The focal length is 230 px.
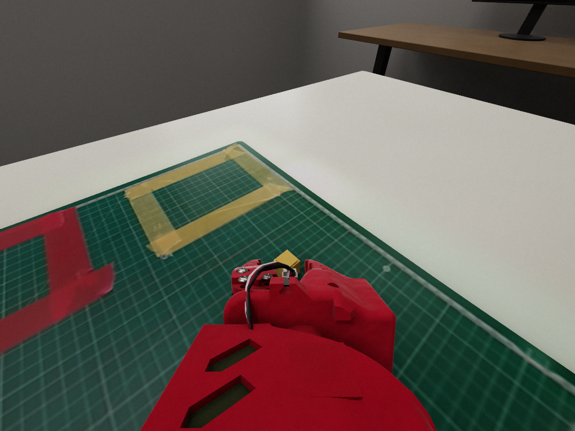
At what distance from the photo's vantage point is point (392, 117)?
1.446 ft

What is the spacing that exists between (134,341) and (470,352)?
0.770 ft

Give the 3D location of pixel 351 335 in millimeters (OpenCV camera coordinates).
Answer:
(24, 45, 84)

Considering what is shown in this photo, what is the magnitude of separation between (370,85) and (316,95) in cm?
16.0

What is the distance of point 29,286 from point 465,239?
1.311 ft

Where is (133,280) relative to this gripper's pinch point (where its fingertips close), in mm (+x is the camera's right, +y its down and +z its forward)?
(-129, 17, 11)

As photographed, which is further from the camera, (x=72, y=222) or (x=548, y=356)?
(x=72, y=222)

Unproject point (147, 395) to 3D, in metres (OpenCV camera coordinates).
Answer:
(-0.086, 0.111, 0.140)

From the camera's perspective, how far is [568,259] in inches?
8.37

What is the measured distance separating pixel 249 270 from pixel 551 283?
263mm

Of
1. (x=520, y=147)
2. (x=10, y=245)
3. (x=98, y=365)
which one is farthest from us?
(x=520, y=147)

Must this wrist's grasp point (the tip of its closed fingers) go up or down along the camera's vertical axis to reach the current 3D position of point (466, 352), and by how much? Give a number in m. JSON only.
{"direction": "down", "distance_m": 0.056}

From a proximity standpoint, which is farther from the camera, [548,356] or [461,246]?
[461,246]

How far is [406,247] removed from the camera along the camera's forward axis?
22.2 cm

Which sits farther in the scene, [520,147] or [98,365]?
[520,147]

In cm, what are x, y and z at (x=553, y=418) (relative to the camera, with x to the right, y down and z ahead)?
(15.5, 11.8, 13.3)

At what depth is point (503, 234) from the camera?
0.23 meters

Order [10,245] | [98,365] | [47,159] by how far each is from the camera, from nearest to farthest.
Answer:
[98,365] → [10,245] → [47,159]

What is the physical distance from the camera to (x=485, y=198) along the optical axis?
0.27 m

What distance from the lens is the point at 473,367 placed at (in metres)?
0.15

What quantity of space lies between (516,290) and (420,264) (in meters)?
0.07

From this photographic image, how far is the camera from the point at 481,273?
0.20 m

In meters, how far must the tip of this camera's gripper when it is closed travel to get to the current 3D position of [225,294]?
0.06

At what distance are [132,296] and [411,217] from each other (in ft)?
0.91

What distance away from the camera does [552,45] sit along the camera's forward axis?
3.402ft

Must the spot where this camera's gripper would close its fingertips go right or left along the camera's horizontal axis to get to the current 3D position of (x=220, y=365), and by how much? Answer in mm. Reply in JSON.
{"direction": "left", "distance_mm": 17}

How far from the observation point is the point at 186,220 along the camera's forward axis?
0.801ft
